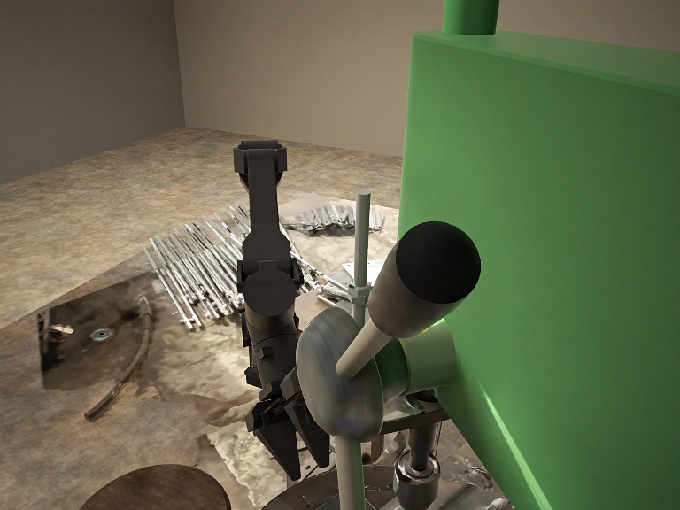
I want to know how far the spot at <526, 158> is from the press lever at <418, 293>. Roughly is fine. My estimate is 6 inches.
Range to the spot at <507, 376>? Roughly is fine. Maybe 11 inches.
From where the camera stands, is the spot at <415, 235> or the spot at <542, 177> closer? the spot at <415, 235>
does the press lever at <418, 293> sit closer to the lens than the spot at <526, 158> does Yes
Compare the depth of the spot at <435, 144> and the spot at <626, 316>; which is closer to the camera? The nearer one is the spot at <626, 316>.
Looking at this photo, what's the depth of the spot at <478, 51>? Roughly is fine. The camera is 11 inches from the spot at <478, 51>.
